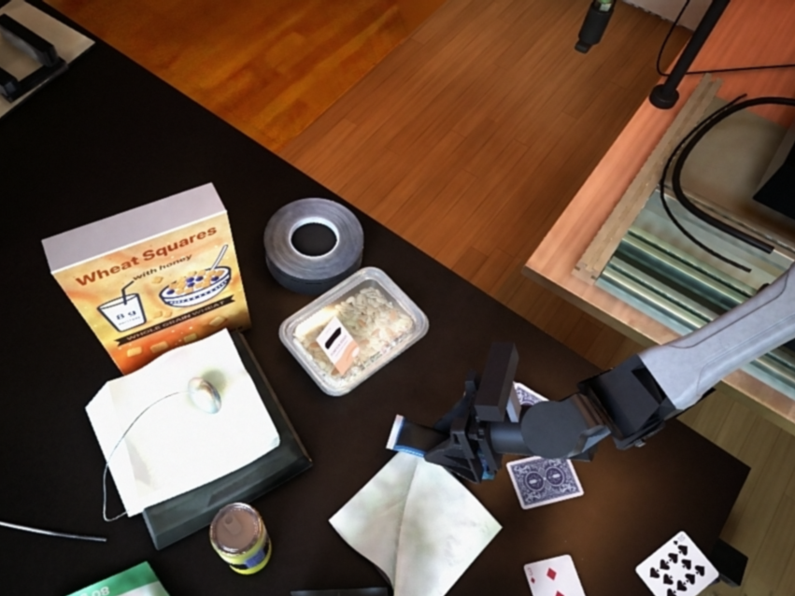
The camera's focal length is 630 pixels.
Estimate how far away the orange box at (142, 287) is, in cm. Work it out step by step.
True size ≈ 19.3 cm
Edges: (77, 309), (236, 256)
Apparent size = √((236 - 77)² + (309 - 256)²) = 168 px
Distance = focal length · true size / apparent size = 630 · 19.3 / 168 = 72.4 cm
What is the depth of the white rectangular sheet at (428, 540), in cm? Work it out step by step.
True size ≈ 16.0 cm
Edges: (370, 481), (461, 574)
Apparent size = √((461 - 370)² + (574 - 481)²) = 130 px
Distance = focal length · true size / apparent size = 630 · 16.0 / 130 = 77.5 cm
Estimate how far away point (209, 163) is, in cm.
111.1
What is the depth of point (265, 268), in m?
1.006
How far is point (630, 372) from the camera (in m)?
0.656
